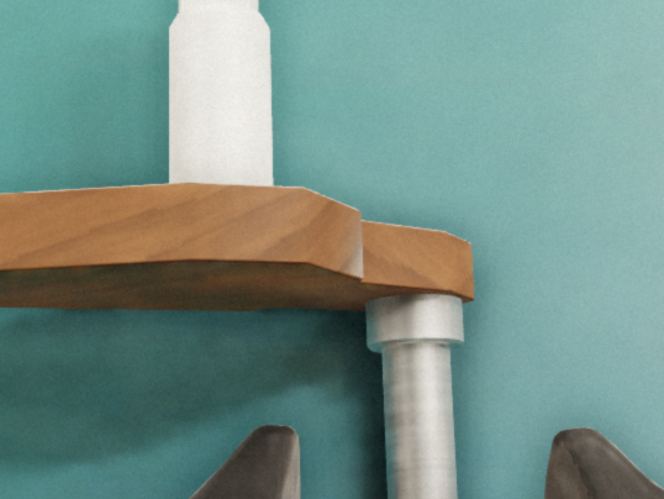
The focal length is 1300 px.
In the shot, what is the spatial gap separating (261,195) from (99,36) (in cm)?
4.9

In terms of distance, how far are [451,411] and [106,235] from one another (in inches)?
1.60

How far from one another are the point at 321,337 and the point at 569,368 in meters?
0.027

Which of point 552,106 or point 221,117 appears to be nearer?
point 221,117

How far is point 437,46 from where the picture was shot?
15.0 cm

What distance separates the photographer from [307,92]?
149 mm

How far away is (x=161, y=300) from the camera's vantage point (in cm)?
12.9

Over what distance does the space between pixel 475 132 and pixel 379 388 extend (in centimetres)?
3.1

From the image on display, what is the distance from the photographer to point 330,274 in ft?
0.389

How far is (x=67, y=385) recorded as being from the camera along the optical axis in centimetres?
14.1

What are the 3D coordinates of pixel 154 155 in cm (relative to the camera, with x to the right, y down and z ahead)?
(-2.0, -1.1, 14.8)

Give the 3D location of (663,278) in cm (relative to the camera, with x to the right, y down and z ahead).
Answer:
(3.6, 0.3, 14.0)

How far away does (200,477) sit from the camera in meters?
0.137

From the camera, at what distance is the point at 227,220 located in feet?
0.369

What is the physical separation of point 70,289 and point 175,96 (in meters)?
0.021

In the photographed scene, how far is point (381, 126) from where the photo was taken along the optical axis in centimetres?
14.8

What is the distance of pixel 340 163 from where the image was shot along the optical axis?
14.7 centimetres

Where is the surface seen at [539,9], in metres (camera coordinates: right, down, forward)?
(0.024, -0.028, 0.151)
